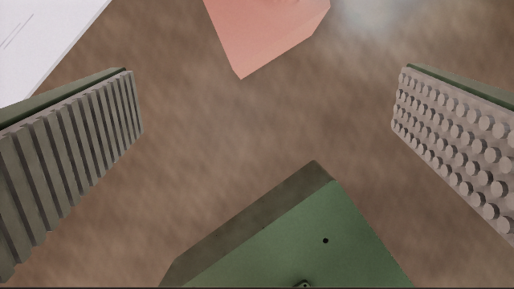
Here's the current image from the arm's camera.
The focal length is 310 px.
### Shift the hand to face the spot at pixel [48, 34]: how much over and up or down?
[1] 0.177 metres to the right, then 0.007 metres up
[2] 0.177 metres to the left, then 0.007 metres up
2

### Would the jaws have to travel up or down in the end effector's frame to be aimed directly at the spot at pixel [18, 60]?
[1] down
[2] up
1

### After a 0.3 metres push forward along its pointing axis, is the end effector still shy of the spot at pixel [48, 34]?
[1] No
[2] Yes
1

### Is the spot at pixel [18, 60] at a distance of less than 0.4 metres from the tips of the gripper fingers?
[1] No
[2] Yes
2

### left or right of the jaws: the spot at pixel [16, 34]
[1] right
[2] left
2

